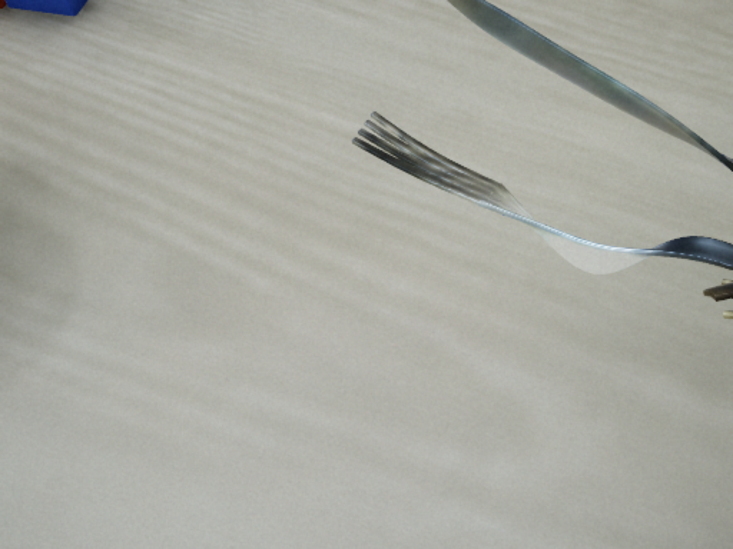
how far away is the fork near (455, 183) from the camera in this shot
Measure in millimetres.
approximately 476 mm

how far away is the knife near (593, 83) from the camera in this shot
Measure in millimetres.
approximately 450 mm

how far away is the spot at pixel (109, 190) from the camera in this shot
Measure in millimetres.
approximately 710 mm

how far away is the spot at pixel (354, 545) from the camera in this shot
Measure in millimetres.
approximately 586 mm

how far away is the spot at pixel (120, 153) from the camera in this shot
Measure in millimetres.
approximately 722 mm

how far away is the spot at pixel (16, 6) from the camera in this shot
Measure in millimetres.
approximately 789 mm

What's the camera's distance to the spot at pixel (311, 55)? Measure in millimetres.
approximately 734 mm

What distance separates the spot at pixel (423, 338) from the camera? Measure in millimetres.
approximately 632 mm

